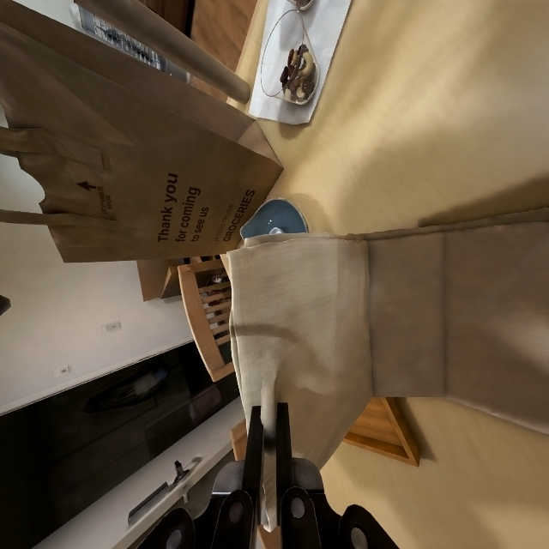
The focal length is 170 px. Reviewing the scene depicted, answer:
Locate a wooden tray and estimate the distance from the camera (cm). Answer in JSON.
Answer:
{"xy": [400, 455], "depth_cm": 25.6}

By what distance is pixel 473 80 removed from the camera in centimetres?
17.6

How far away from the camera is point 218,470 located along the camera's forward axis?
1244 mm

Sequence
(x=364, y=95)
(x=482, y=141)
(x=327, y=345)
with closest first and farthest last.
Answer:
(x=327, y=345), (x=482, y=141), (x=364, y=95)

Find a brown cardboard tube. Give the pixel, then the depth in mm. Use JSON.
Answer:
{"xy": [165, 42], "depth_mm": 290}

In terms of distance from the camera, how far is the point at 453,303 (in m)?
0.205

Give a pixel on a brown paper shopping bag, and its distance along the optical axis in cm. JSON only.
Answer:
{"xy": [159, 156], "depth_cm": 24.9}

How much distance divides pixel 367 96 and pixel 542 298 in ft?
1.019

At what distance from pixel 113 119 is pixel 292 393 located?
0.348 meters

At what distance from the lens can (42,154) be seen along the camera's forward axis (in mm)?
200

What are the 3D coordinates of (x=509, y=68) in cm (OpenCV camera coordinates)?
(22.1, -19.4, 16.0)

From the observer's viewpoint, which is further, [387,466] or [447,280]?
[387,466]

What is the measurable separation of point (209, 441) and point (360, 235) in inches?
71.25

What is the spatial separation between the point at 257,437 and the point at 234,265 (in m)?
0.086

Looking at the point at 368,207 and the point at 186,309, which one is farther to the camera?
the point at 186,309

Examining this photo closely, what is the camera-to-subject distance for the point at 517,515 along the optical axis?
0.645ft

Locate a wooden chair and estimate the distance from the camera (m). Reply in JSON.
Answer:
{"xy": [196, 322], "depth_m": 0.674}

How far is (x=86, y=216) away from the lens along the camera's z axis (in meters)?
0.269

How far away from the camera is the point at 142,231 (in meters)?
0.338

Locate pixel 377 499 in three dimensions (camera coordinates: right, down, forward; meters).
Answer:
(0.193, 0.423, 0.320)

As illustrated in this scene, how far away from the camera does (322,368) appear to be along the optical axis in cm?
15.2
